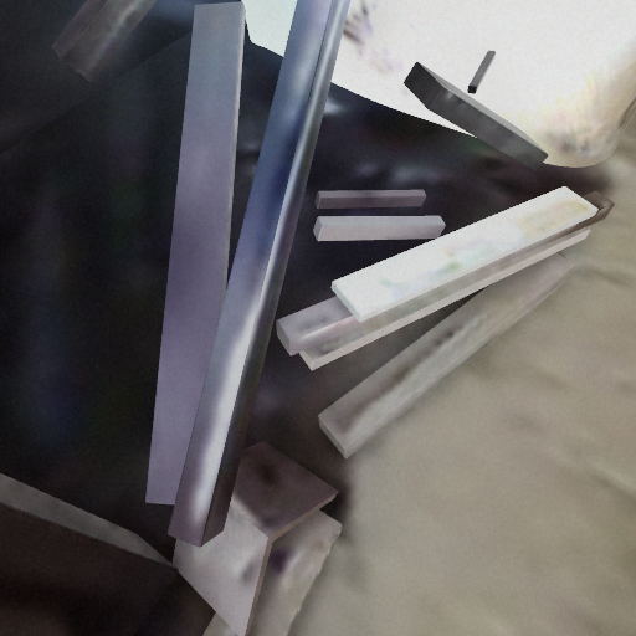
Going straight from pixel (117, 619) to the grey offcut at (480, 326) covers 211mm.
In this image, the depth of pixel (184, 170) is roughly 209mm.
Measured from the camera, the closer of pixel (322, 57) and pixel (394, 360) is pixel (322, 57).
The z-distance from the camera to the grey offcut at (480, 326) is 255mm.
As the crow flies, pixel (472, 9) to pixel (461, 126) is 104mm.
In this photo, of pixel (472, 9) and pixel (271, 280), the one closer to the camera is pixel (271, 280).
